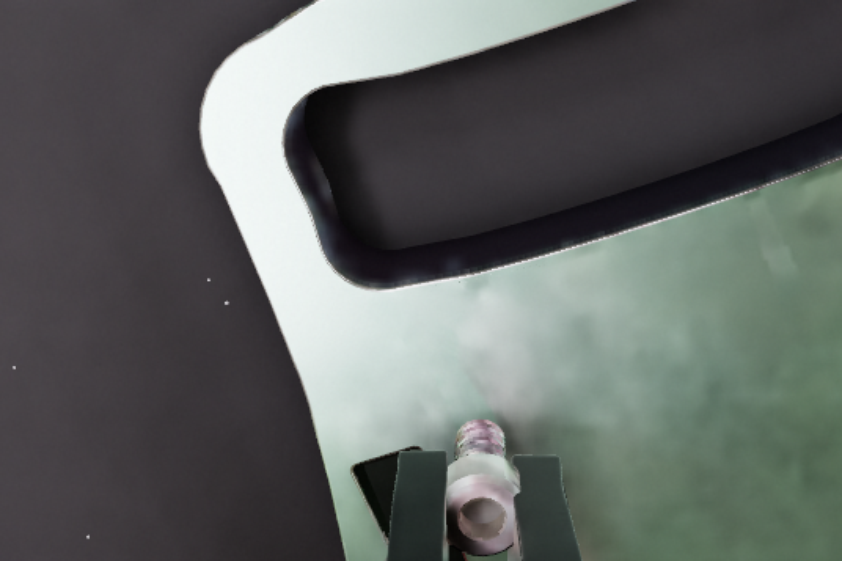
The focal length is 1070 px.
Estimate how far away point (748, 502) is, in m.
0.179
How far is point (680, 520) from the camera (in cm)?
18.0
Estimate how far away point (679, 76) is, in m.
0.176
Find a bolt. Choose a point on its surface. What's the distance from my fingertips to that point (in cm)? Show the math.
Where the fingertips would meet: at (481, 509), depth: about 16.1 cm
Bolt: at (476, 492), depth: about 14.4 cm
Ahead = object depth - fingertip depth = 14.4 - 16.1 = -1.7 cm
Right of the fingertips: about -0.1 cm
Down from the fingertips: about -0.6 cm
Distance = sqrt(ahead^2 + right^2 + down^2) = sqrt((-1.7)^2 + (-0.1)^2 + (-0.6)^2) = 1.8 cm
